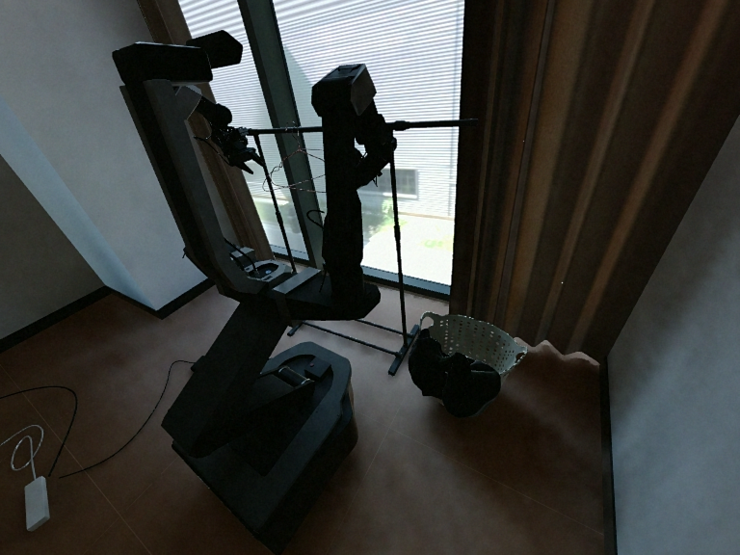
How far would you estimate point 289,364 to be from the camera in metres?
1.29

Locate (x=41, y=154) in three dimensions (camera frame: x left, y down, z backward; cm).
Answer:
(163.1, -61.1, -145.1)

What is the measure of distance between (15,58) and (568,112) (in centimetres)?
231.9

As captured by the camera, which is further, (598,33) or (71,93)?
(71,93)

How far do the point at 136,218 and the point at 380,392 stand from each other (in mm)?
1816

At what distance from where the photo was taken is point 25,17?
1.31m

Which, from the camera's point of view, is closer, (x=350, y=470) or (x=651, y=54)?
(x=651, y=54)

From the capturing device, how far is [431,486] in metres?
1.08

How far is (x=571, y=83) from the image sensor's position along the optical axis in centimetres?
94.6

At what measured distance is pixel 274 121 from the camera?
1.71 metres

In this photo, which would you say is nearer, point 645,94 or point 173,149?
point 173,149

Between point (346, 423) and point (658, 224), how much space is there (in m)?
1.29

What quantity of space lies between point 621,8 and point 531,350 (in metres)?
1.33

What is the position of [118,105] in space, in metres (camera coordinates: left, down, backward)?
(1.413, -0.964, -1.636)

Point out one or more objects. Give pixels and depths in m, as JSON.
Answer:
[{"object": "black shirt", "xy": [420, 376], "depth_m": 1.182}, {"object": "black garment", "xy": [464, 392], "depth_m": 1.061}, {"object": "clothes rack", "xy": [397, 234], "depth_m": 1.199}, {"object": "white laundry basket", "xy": [436, 330], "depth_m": 1.389}]

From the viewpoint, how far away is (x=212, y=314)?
6.754 feet

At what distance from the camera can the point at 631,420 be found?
0.94 metres

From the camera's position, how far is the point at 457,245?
1.40 meters
